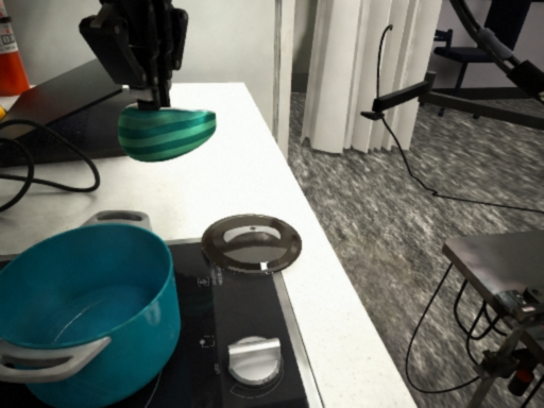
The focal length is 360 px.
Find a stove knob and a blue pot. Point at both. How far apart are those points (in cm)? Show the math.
Stove knob: pixel (245, 368), depth ≈ 26.8 cm
Blue pot: pixel (56, 303), depth ≈ 29.2 cm
Offset across the image ≈ 16.1 cm
Depth offset = 29.2 - 26.8 = 2.4 cm
Straight-line distance = √(offset across the image² + depth offset²) = √(16.1² + 2.4²) = 16.3 cm
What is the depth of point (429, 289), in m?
1.574
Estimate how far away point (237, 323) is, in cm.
31.0
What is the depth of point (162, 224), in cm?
43.3
